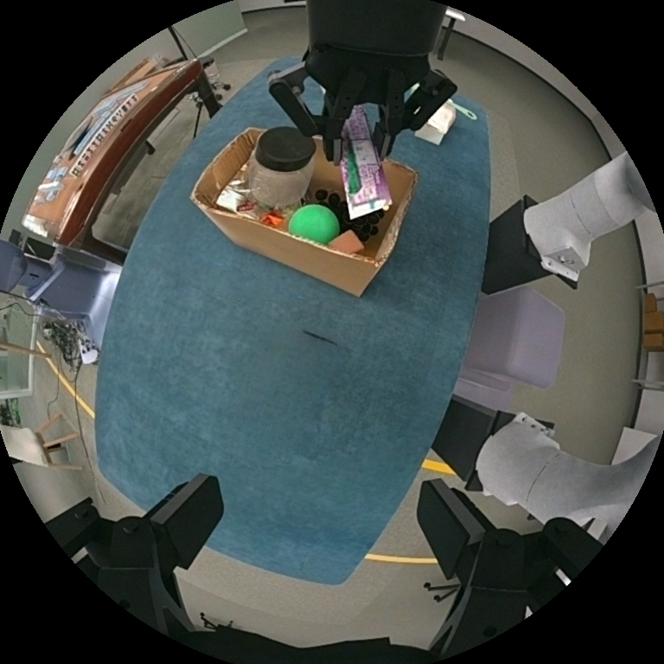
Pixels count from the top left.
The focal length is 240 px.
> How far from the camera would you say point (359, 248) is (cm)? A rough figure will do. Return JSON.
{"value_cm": 26}
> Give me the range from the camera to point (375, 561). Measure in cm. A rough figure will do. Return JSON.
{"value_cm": 105}
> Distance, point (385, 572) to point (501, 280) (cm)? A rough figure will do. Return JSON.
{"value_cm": 192}
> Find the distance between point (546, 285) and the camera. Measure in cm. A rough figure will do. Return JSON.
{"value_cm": 114}
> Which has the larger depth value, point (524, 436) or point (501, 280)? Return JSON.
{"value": "point (501, 280)"}
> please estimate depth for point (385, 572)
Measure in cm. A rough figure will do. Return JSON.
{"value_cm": 104}
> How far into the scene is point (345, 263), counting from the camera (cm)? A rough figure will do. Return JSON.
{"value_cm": 23}
